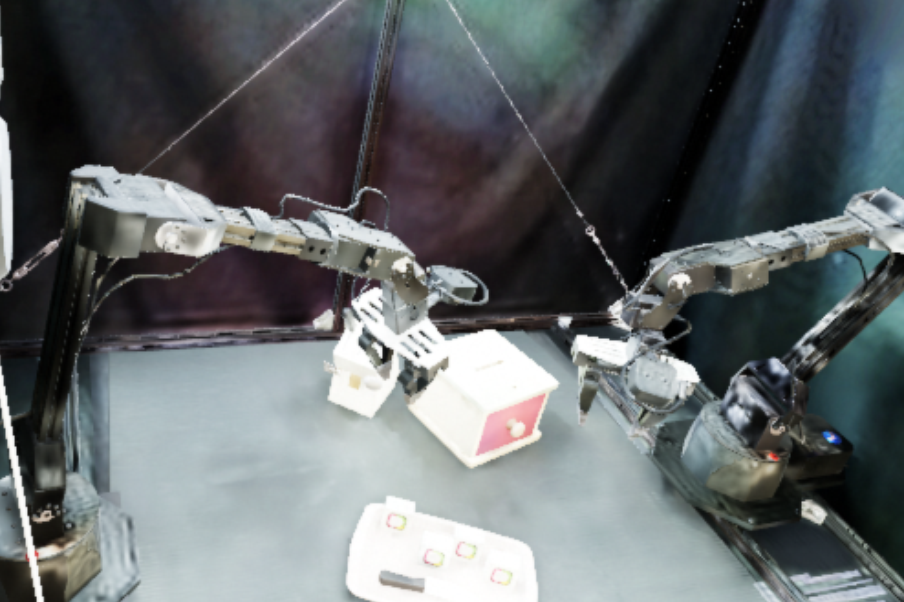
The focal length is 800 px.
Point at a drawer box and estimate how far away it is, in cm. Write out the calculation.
Location: (487, 374)
Edges: (448, 446), (523, 353)
Size in pixels = sqrt((523 - 448)**2 + (446 - 353)**2) = 119 px
Physical size ~ 18.4 cm
Distance from the camera = focal length * physical size / size in pixels = 800 * 18.4 / 119 = 123.7 cm
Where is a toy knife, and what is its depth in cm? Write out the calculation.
Location: (407, 580)
Edges: (379, 574), (479, 599)
Size in pixels = sqrt((479 - 379)**2 + (599 - 574)**2) = 103 px
Physical size ~ 12.2 cm
Distance from the camera = focal length * physical size / size in pixels = 800 * 12.2 / 103 = 94.8 cm
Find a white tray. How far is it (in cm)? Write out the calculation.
Location: (396, 551)
Edges: (351, 546), (537, 596)
Size in pixels = sqrt((537 - 351)**2 + (596 - 546)**2) = 193 px
Physical size ~ 22.9 cm
Distance from the camera = focal length * physical size / size in pixels = 800 * 22.9 / 193 = 94.9 cm
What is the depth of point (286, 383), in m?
1.249
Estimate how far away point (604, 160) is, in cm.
137.6
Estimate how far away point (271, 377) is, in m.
1.255
